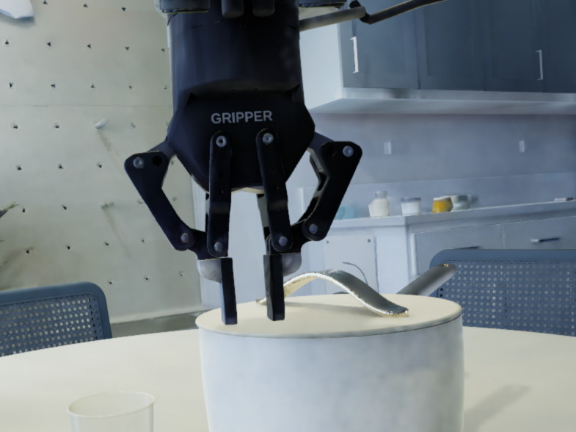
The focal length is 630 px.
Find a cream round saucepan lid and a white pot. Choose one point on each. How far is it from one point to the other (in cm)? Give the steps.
Cream round saucepan lid: at (340, 318), depth ≈ 43.9 cm
White pot: at (362, 430), depth ≈ 39.9 cm
Difference in the image plane ≈ 6.8 cm
Depth difference = 43.9 - 39.9 = 4.0 cm
Distance = √(difference in the image plane² + depth difference²) = √(6.8² + 4.0²) = 7.9 cm
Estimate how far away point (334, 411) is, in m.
0.398
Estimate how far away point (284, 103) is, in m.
0.351
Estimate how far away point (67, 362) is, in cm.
97.5
